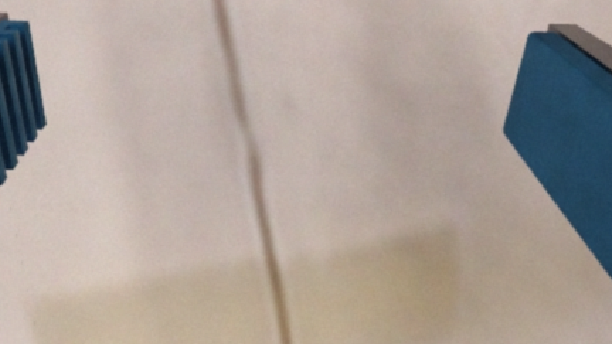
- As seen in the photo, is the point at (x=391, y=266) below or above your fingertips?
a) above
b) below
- b
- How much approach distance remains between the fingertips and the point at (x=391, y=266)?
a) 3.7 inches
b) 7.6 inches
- a
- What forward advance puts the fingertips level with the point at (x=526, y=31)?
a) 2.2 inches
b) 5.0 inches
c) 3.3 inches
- b
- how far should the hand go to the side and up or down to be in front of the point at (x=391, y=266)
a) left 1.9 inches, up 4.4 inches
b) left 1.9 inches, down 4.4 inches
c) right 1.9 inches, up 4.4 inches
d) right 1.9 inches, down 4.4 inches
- d
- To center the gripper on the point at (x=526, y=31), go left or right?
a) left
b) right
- b
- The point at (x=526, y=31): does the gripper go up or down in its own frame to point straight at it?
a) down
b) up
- a
